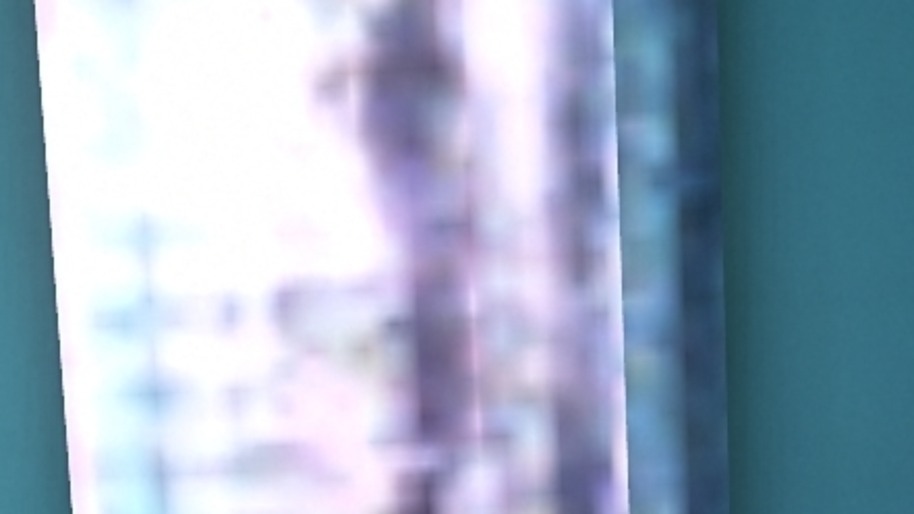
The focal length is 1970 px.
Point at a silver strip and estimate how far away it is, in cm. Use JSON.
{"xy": [517, 512], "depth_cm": 11.1}
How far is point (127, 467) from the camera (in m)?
0.112
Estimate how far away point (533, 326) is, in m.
0.109
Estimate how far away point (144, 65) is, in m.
0.108
